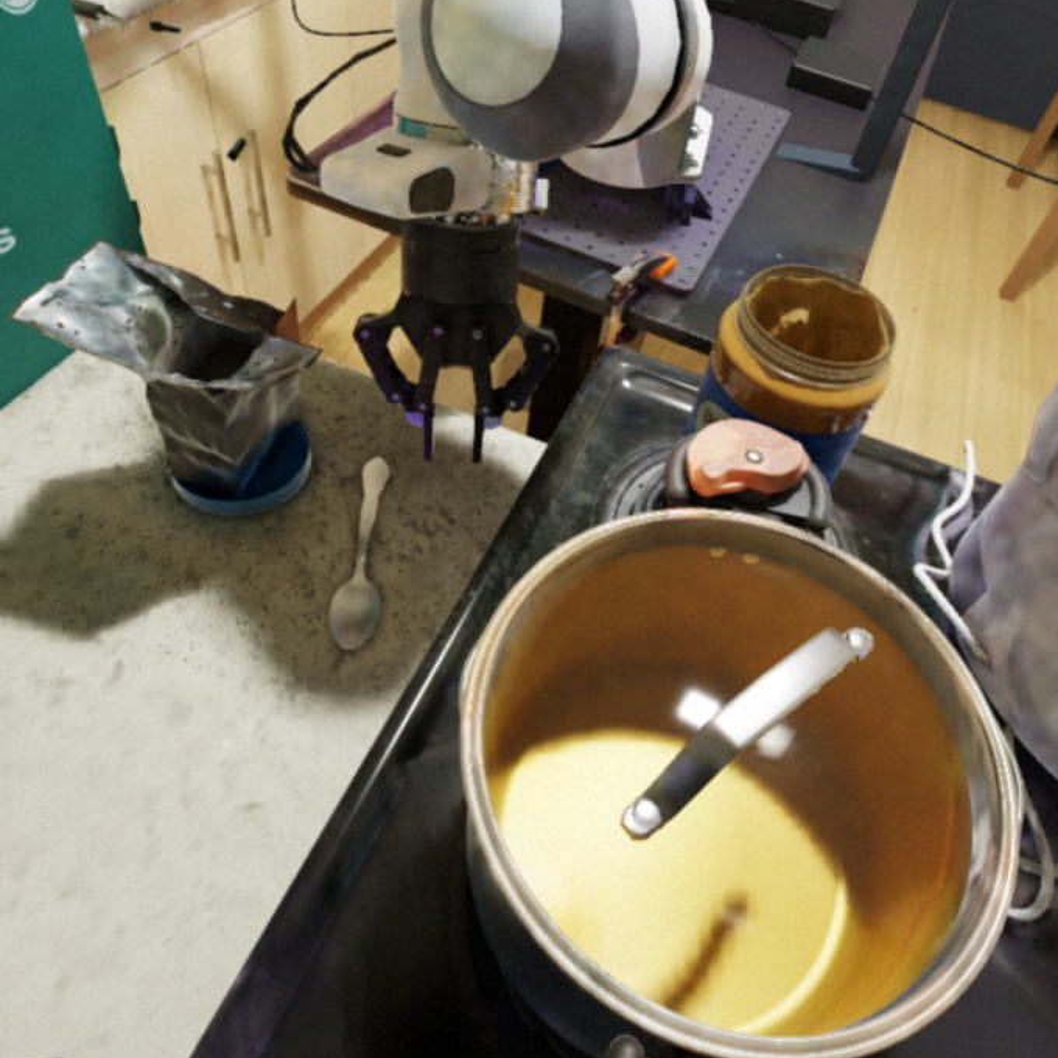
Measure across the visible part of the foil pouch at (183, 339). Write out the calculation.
Physical size ≈ 17.1 cm
Edge pixels: (88, 248), (280, 432)
Size in the image = sqrt((280 - 88)^2 + (432 - 248)^2) = 266 px
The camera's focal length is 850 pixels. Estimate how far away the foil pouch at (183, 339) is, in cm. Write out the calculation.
Distance = focal length * physical size / size in the image = 850 * 17.1 / 266 = 54.6 cm
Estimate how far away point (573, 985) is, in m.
0.303
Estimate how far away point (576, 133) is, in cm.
37.7
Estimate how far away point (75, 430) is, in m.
0.626
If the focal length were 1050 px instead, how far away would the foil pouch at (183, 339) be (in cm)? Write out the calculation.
Distance = focal length * physical size / size in the image = 1050 * 17.1 / 266 = 67.5 cm
